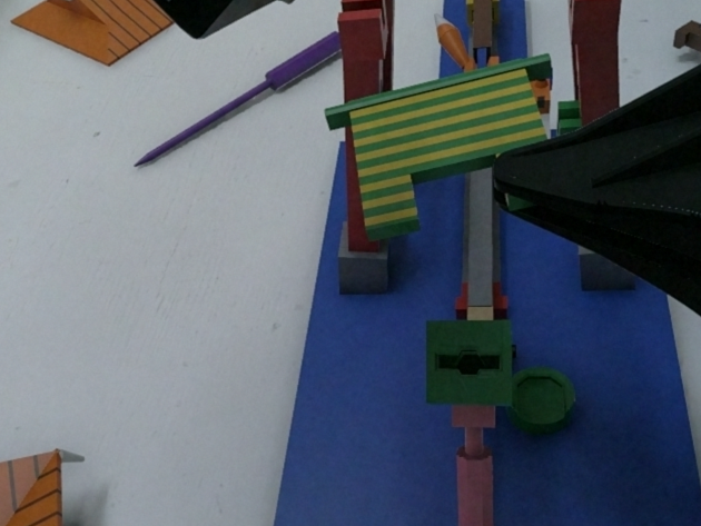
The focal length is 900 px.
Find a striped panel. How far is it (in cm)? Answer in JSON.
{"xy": [437, 141], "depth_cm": 32.1}
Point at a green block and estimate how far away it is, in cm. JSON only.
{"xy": [481, 344], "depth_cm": 25.7}
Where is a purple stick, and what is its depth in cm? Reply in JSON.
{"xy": [272, 81], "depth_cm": 66.2}
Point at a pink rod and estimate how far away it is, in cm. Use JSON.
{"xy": [470, 453], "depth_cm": 31.2}
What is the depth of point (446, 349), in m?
0.260
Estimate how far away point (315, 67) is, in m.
0.681
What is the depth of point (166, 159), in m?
0.637
